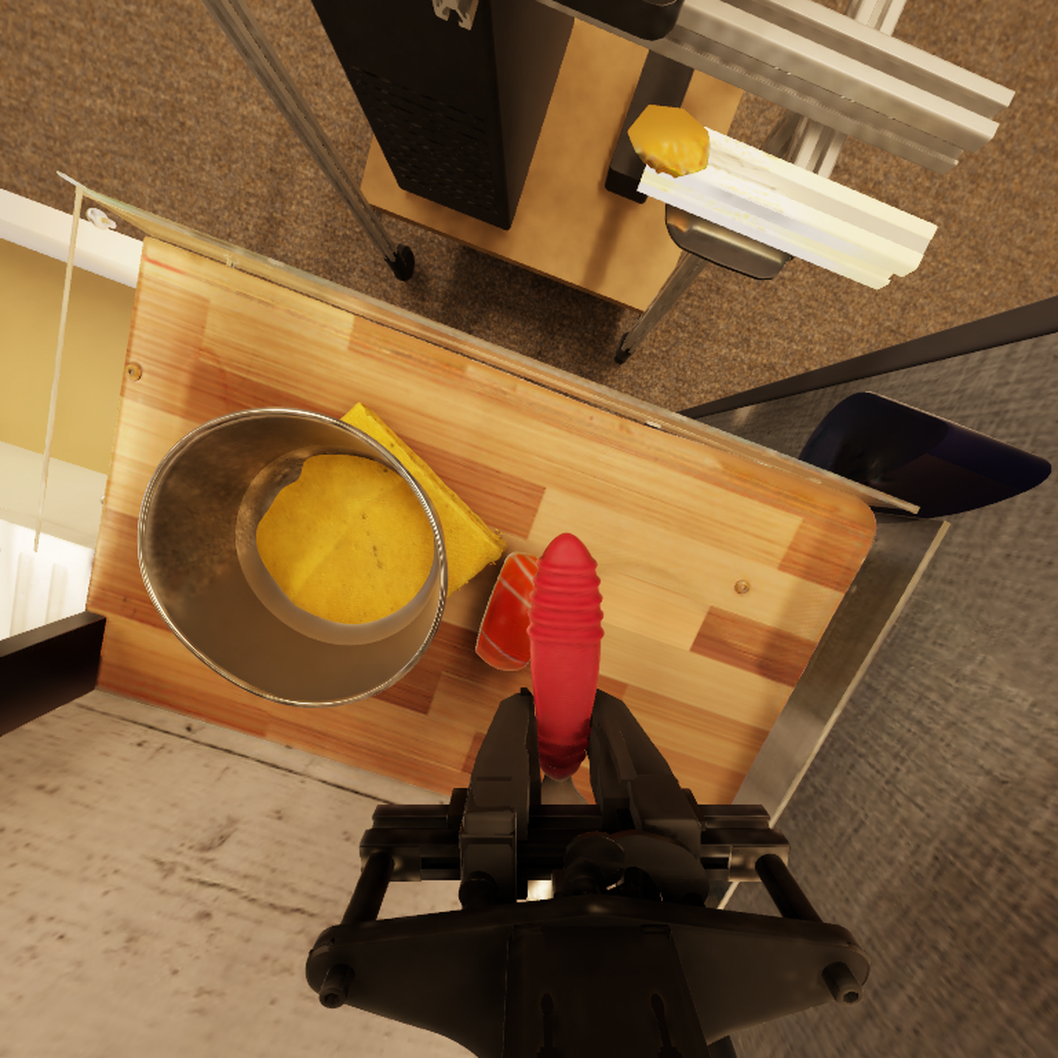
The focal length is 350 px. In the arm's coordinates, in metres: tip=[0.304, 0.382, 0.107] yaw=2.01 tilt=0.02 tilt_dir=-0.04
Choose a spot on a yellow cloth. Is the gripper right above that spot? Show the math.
Yellow cloth: at (313, 539)
Spot straight below the gripper: (550, 631)
Error right in the image ≈ -0.121 m
Error up in the image ≈ 0.055 m
Image right, in the arm's axes = (cos(yaw), sin(yaw)) = (cos(2.01), sin(2.01)) = (-0.425, 0.905)
Image up, in the arm's axes = (-sin(yaw), cos(yaw)) = (-0.905, -0.425)
Move = error right × image right + error up × image up = -0.121 × (-0.425, 0.905) + 0.055 × (-0.905, -0.425) = (0.002, -0.133) m
Goal = tip + move = (0.304, 0.382) + (0.002, -0.133) = (0.306, 0.249) m
Length of the move = √(0.002² + (-0.133)²) = 0.133 m
Lined up (within 0.02 m)? 0.133 ≥ 0.02, so no
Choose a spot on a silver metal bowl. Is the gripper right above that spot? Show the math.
Silver metal bowl: at (197, 478)
Spot straight below the gripper: (550, 631)
Error right in the image ≈ -0.145 m
Error up in the image ≈ 0.086 m
Image right, in the arm's axes = (cos(yaw), sin(yaw)) = (cos(2.01), sin(2.01)) = (-0.425, 0.905)
Image up, in the arm's axes = (-sin(yaw), cos(yaw)) = (-0.905, -0.425)
Move = error right × image right + error up × image up = -0.145 × (-0.425, 0.905) + 0.086 × (-0.905, -0.425) = (-0.016, -0.168) m
Goal = tip + move = (0.304, 0.382) + (-0.016, -0.168) = (0.288, 0.214) m
Length of the move = √((-0.016)² + (-0.168)²) = 0.169 m
Lined up (within 0.02 m)? 0.169 ≥ 0.02, so no
